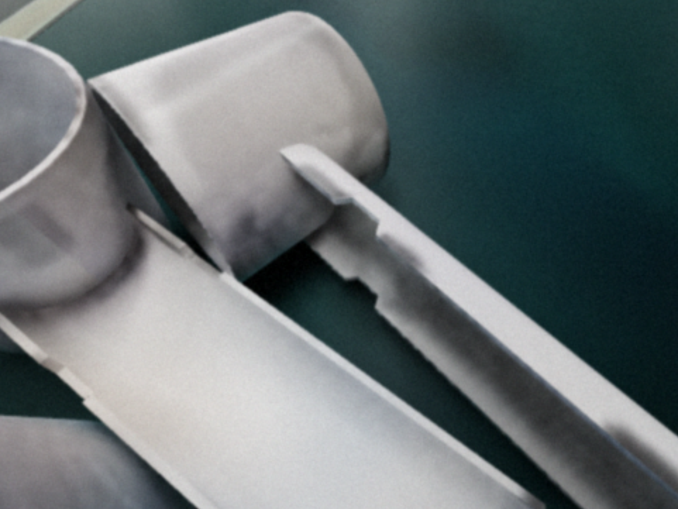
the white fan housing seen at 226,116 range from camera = 0.08 metres
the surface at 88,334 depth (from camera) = 0.09 metres
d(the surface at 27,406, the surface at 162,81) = 0.09 metres
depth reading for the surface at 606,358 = 0.09 metres
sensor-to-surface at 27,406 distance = 0.11 metres
